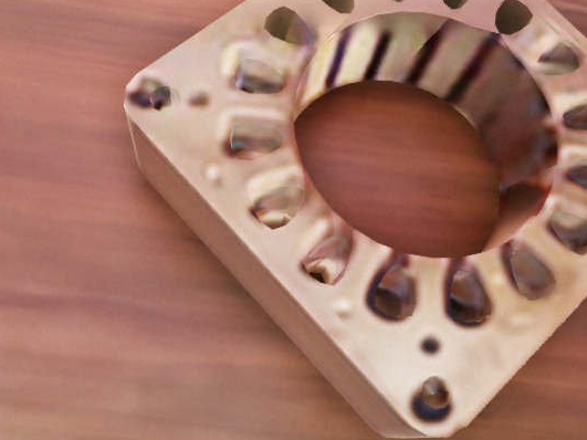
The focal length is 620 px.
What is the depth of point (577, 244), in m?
0.108
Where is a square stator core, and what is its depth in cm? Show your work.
Position in the image: (196, 104)
Edge pixels: (237, 6), (568, 316)
Size in the image = sqrt((568 - 237)^2 + (316 - 6)^2) = 453 px
Physical size: about 7.5 cm
Depth = focal length * physical size / size in the image = 620 * 7.5 / 453 = 10.3 cm
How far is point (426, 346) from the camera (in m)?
0.093
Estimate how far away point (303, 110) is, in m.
0.126
